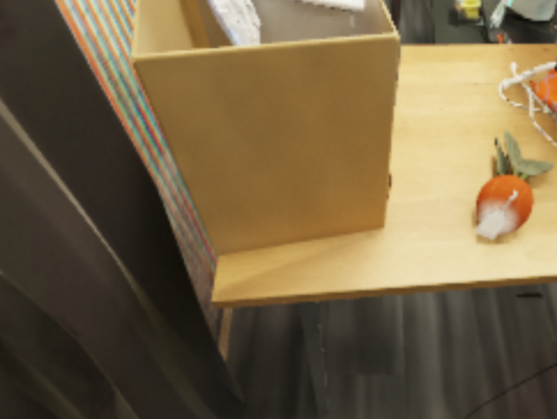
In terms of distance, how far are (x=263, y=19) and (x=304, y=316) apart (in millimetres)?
491

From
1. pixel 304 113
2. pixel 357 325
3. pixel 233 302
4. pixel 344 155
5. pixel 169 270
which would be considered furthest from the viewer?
pixel 357 325

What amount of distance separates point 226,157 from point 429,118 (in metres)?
0.45

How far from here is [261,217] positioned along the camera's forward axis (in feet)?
2.07

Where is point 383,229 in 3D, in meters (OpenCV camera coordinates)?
(0.164, 0.029, 0.675)

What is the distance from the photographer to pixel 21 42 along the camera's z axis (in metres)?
0.56

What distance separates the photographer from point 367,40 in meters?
0.44

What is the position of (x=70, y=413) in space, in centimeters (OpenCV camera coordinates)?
(-23.1, 24.1, 61.2)

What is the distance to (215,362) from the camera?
114.8cm

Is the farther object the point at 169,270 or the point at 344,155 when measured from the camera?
the point at 169,270

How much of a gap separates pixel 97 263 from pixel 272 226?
0.23 metres

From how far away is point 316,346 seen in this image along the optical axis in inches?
36.67

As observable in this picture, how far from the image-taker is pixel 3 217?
0.56 m

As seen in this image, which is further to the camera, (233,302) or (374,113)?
(233,302)

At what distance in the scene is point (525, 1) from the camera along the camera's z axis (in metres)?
1.16

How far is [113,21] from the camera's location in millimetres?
996

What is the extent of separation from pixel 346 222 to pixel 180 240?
69.8 cm
